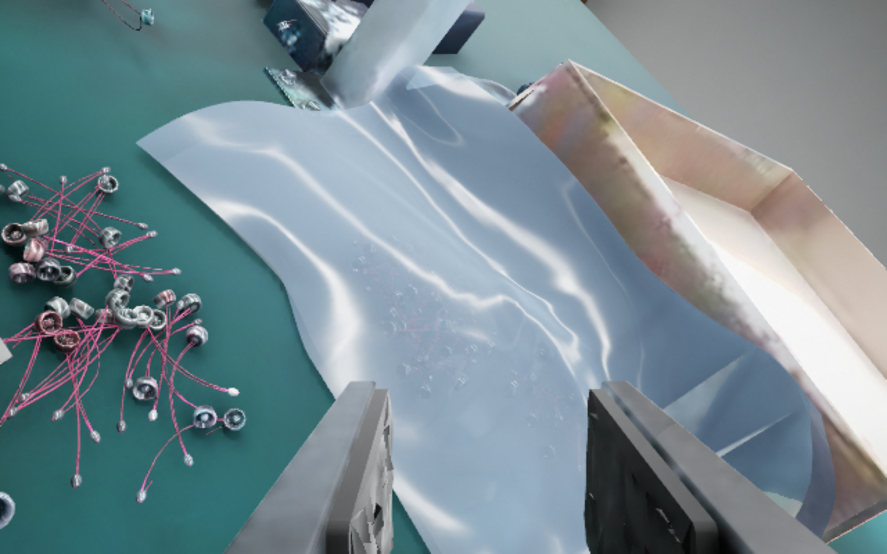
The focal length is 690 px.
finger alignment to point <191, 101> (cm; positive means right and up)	(-13.1, 8.6)
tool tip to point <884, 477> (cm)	24.2
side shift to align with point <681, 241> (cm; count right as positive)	11.6
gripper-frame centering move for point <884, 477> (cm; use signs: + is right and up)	(16.7, -7.0)
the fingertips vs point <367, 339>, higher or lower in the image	lower
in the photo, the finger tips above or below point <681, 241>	below
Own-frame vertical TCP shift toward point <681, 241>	up
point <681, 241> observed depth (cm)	35.6
